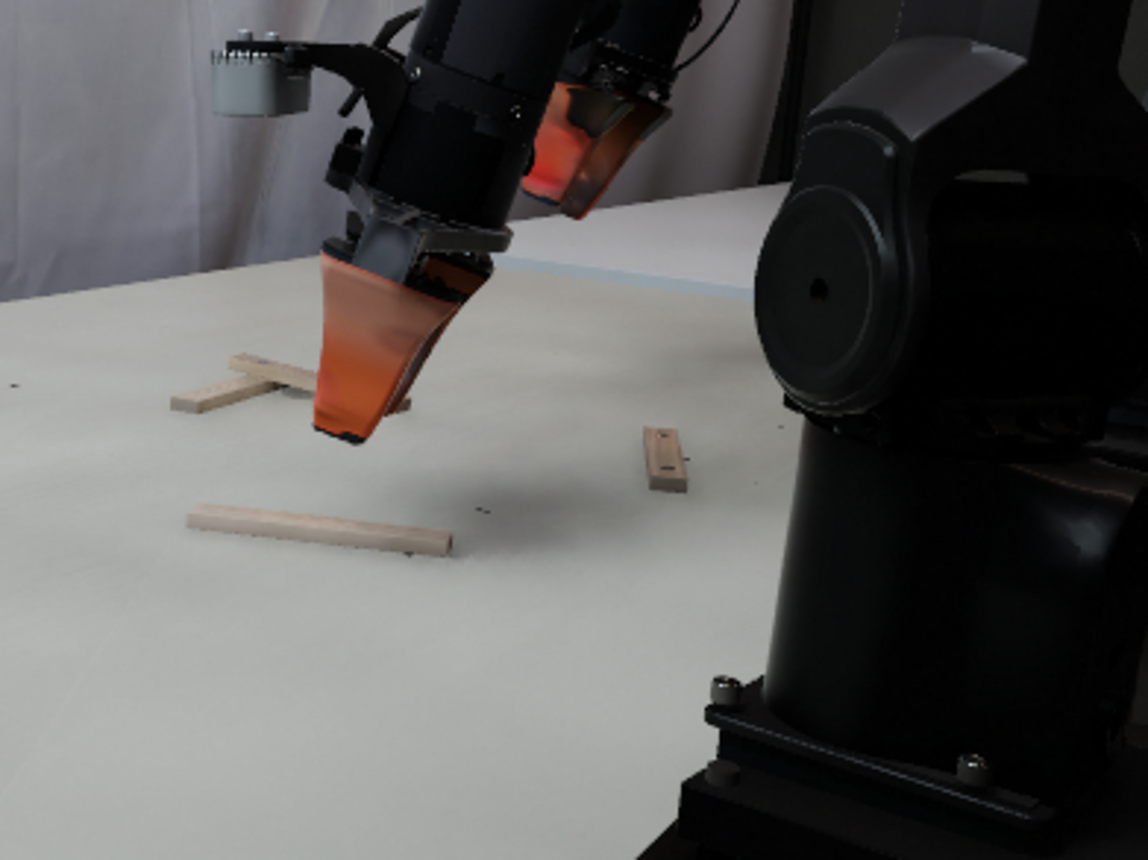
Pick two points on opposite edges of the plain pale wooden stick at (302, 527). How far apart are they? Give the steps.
Real size ≈ 11.0 cm
Edges: (188, 515), (451, 544)
Size in the image = √((451 - 188)² + (544 - 515)²) = 265 px
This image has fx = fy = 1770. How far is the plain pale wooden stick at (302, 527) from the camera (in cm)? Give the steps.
Depth = focal length × real size / size in the image = 1770 × 11.0 / 265 = 73.5 cm
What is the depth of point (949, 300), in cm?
42.6
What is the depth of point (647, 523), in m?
0.78
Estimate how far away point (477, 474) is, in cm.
85.0
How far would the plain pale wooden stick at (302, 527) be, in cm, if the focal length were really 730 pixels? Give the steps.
Depth = focal length × real size / size in the image = 730 × 11.0 / 265 = 30.3 cm
